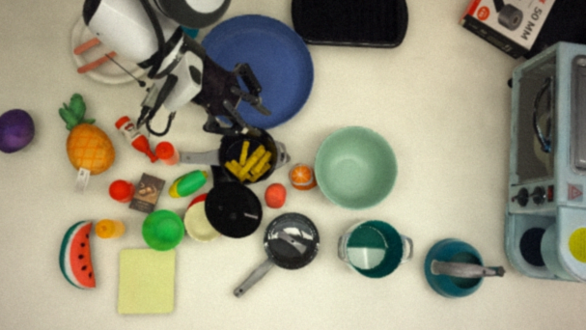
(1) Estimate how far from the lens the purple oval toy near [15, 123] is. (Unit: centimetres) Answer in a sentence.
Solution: The purple oval toy near [15, 123] lies at roughly 96.9cm from the camera.
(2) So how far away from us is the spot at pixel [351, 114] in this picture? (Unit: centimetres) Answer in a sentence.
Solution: Relative to the camera, the spot at pixel [351, 114] sits at a depth of 110.5cm.
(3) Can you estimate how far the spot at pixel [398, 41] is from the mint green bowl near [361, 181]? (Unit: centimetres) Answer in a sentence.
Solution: The actual distance between the mint green bowl near [361, 181] and the spot at pixel [398, 41] is close to 31.9cm.
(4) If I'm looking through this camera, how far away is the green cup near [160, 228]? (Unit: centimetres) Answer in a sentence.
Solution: Measured from the camera, the green cup near [160, 228] is 102.7cm away.
